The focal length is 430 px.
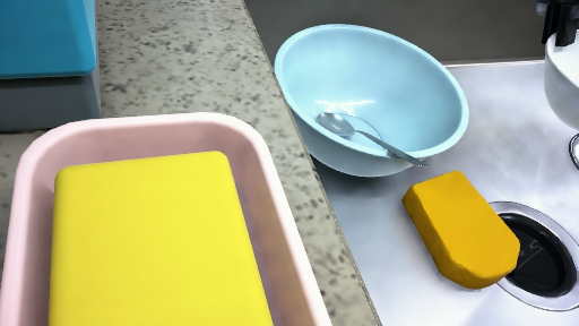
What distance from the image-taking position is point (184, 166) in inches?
5.78

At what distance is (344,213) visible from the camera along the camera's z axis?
39.7 centimetres

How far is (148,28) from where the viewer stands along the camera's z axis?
0.900 ft

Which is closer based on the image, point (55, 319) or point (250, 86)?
point (55, 319)

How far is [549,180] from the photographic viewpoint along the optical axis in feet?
1.57

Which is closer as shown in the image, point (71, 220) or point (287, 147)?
point (71, 220)

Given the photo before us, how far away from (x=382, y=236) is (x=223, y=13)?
232 millimetres

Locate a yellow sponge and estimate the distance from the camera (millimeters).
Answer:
[466, 262], 355 millimeters

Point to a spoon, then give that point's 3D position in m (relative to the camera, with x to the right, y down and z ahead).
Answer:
(333, 122), at (0.047, -0.043, 0.468)

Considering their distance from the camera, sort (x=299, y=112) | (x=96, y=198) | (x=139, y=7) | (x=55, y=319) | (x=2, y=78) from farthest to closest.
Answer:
(x=299, y=112), (x=139, y=7), (x=2, y=78), (x=96, y=198), (x=55, y=319)

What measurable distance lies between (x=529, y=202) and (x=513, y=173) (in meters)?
0.04

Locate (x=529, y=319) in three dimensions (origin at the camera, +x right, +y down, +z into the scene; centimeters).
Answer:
(20.0, 13.0, 36.0)

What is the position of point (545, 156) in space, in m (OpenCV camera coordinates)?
(0.299, -0.007, 0.505)

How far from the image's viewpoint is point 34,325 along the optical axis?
11.8 centimetres

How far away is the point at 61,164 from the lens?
6.11 inches

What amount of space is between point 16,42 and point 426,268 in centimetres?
33.6

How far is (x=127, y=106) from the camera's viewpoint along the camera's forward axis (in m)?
0.23

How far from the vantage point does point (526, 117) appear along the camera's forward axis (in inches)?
21.49

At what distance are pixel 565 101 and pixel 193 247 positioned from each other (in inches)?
14.87
